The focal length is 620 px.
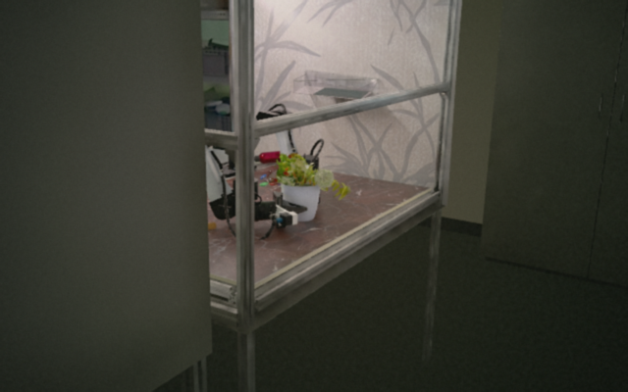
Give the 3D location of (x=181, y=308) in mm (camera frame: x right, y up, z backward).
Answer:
(-257, -217, -1192)

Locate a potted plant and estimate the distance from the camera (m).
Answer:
(309, 182), 1.969 m

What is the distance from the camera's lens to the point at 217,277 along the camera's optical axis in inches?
59.63

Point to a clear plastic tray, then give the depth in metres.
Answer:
(363, 85), 2.495 metres

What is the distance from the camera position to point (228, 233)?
5.955 ft

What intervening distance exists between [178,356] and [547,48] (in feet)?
8.886

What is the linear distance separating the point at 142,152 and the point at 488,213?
2.845m

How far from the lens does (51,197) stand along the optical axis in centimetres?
91.1

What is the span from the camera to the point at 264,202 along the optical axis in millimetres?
1851

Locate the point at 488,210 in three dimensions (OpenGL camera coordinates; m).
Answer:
(1.006, -0.082, -3.569)

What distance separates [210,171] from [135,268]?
2.597ft

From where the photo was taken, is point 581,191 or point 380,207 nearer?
point 380,207

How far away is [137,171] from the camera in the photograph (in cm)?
104.5

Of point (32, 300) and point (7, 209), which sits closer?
point (7, 209)

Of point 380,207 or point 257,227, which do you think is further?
point 380,207

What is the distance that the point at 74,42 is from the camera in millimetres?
902

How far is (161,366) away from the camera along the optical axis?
1171mm

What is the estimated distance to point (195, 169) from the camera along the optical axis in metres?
1.166

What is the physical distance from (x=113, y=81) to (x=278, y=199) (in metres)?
0.905
